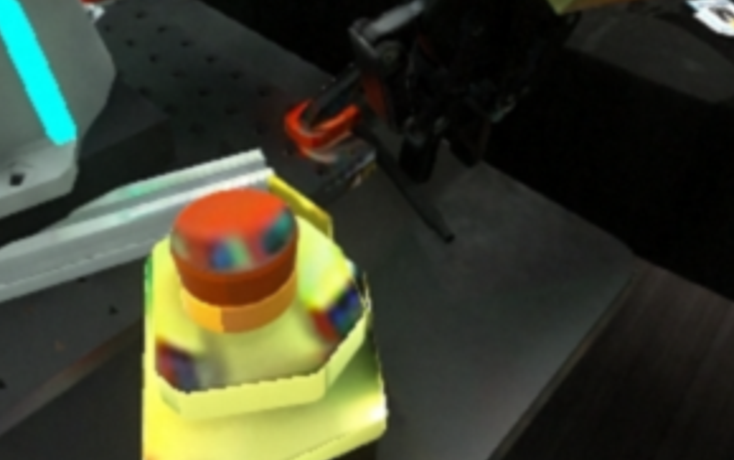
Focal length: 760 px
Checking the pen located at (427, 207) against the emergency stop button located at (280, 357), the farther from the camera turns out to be the pen.
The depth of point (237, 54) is 0.52 metres.
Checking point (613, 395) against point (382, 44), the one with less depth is point (382, 44).
